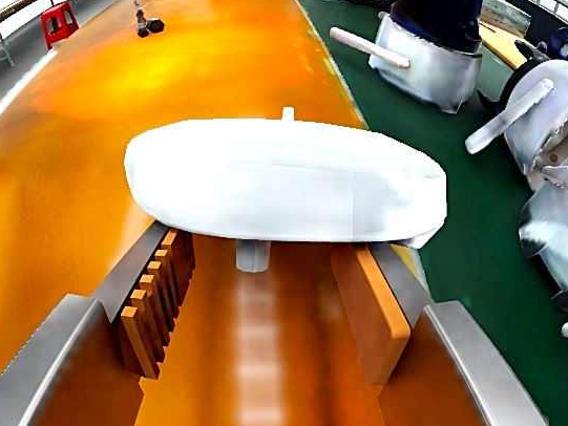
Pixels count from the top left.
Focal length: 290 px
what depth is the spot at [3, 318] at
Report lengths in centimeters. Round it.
10 cm.
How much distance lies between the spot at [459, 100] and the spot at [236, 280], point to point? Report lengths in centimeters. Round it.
27 cm.
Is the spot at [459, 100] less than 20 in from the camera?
Yes.
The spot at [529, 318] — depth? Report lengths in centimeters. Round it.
14 cm.
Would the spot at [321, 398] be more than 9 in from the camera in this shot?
No.
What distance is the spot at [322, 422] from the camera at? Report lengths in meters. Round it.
0.10 m.
